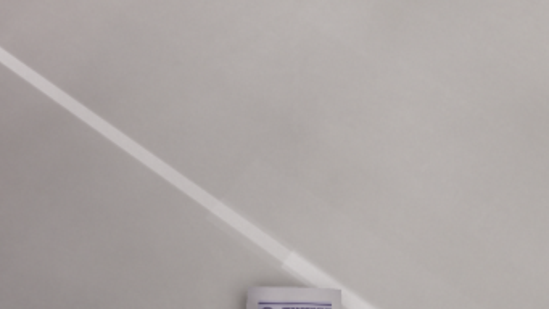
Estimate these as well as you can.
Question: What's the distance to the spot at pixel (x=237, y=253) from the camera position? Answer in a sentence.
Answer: Looking through the camera, the spot at pixel (x=237, y=253) is about 233 millimeters away.

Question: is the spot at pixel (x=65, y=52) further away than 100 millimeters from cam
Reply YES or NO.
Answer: YES

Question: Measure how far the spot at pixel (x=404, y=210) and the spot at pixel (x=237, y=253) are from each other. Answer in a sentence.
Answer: The distance from the spot at pixel (x=404, y=210) to the spot at pixel (x=237, y=253) is 88 millimeters.

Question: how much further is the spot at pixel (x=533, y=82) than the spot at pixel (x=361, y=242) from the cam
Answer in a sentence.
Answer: With the spot at pixel (x=361, y=242) set to zero depth, the spot at pixel (x=533, y=82) sits at 40 millimeters.

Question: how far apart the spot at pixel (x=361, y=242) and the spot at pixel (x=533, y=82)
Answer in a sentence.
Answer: The segment joining the spot at pixel (x=361, y=242) and the spot at pixel (x=533, y=82) has a length of 147 millimeters.

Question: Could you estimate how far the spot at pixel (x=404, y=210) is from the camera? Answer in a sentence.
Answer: The z-distance from the camera to the spot at pixel (x=404, y=210) is 240 millimeters.

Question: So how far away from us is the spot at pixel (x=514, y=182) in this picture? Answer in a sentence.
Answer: Along the camera's viewing axis, the spot at pixel (x=514, y=182) is 244 millimeters out.

